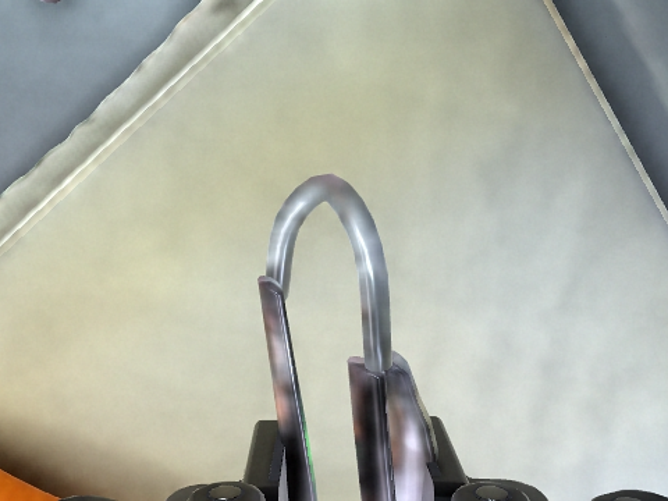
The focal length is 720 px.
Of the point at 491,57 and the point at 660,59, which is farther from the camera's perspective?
the point at 660,59

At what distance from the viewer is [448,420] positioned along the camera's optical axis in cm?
25.7

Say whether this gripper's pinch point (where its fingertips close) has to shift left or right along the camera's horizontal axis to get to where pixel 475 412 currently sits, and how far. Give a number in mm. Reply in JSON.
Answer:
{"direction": "right", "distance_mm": 47}

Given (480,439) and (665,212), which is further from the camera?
(480,439)

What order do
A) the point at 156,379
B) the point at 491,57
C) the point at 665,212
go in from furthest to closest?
1. the point at 156,379
2. the point at 665,212
3. the point at 491,57

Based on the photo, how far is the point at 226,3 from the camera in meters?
0.222

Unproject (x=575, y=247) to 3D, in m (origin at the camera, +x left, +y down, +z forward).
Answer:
(-0.075, -0.001, 0.226)

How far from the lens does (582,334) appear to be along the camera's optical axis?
0.241m

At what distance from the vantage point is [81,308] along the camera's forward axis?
23.4 cm

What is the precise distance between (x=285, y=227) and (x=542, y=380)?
0.559 feet

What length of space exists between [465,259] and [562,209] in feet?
0.107

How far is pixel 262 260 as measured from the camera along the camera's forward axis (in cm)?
22.7

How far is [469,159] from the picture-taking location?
0.695 feet

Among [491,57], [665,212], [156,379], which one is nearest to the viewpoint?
[491,57]

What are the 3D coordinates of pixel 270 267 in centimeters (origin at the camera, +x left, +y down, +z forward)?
(1.0, 0.3, 11.1)

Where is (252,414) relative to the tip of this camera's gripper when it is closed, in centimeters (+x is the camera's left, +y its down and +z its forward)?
(3.2, 1.2, 10.1)

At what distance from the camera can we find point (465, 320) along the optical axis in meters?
0.238

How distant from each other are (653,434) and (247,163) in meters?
0.174

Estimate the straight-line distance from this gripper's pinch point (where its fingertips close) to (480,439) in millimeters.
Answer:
121

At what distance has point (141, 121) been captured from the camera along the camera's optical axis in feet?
0.675

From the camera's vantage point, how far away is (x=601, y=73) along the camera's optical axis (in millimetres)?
237

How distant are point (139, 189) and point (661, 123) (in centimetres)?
17.3

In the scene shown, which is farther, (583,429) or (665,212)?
(583,429)

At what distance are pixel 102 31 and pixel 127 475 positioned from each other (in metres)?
0.158

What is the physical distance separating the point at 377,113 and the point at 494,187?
0.042 m

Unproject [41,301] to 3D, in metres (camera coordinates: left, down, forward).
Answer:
(0.095, 0.016, 0.233)

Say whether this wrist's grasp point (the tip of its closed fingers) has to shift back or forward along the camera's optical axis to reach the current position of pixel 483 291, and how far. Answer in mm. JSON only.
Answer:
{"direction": "forward", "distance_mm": 79}
